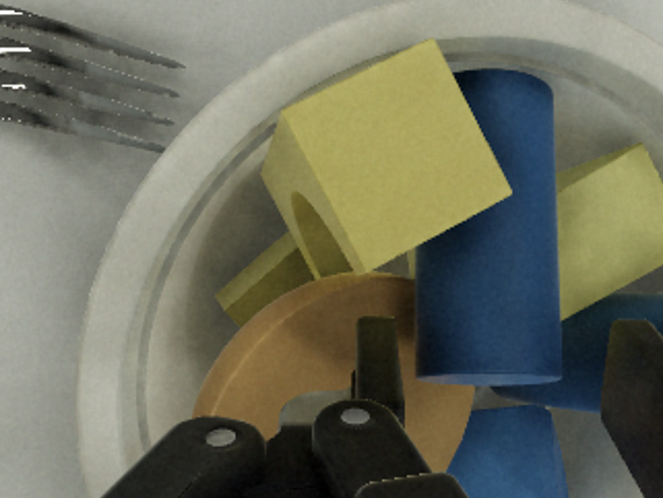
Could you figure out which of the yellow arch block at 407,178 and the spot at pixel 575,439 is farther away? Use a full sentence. Looking at the yellow arch block at 407,178 and the spot at pixel 575,439, the one further back is the spot at pixel 575,439.
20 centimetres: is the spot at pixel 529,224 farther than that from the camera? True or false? False.
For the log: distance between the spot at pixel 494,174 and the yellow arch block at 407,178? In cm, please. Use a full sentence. Measured point to point, the spot at pixel 494,174 and the yellow arch block at 407,178 are 1.5 centimetres apart.
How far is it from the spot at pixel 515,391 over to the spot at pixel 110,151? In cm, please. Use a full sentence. The Euclidean distance from the spot at pixel 515,391 to the spot at pixel 110,151 measures 11.5 centimetres.
